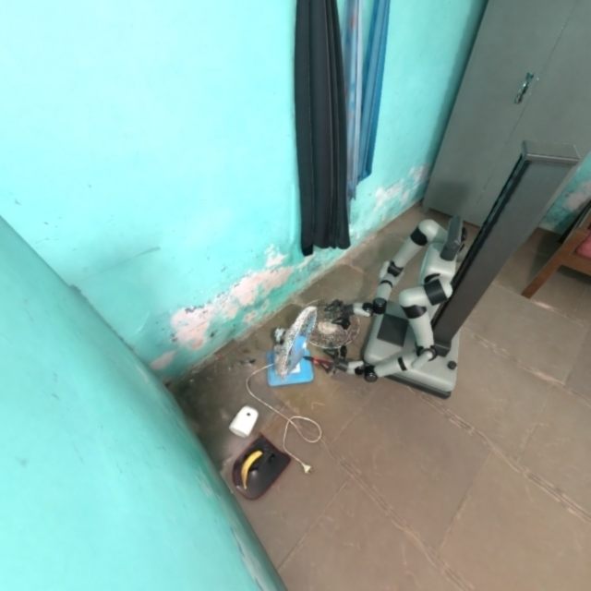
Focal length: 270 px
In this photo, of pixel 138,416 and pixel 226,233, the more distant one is pixel 226,233.
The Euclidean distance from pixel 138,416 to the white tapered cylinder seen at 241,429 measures 0.7m.
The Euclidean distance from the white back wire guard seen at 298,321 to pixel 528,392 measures 1.4m.
